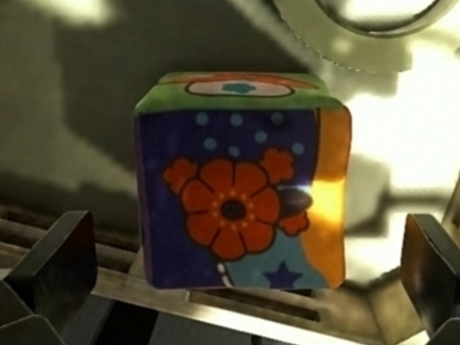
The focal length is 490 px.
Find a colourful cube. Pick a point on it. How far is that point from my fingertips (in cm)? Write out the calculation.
Where the fingertips would meet: at (250, 223), depth ≈ 15.0 cm
Colourful cube: at (206, 220), depth ≈ 18.7 cm
Ahead = object depth - fingertip depth = 18.7 - 15.0 = 3.7 cm
Right of the fingertips ≈ -1.7 cm
Down from the fingertips ≈ 0.6 cm
Straight-line distance = √(ahead² + right² + down²) = √(3.7² + (-1.7)² + 0.6²) = 4.1 cm
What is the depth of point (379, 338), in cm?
24.0
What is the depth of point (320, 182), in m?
0.180
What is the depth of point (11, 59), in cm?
25.0
